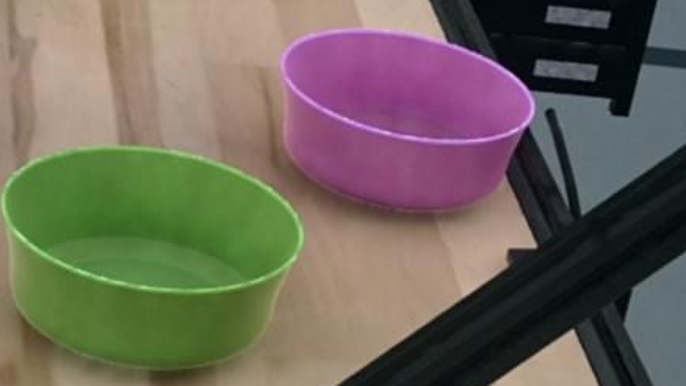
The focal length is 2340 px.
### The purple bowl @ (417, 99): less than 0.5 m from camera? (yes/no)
No.

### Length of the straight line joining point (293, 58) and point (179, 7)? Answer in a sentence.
A string stretched from point (293, 58) to point (179, 7) would measure 0.155 m.

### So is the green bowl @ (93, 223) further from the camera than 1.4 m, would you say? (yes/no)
No.

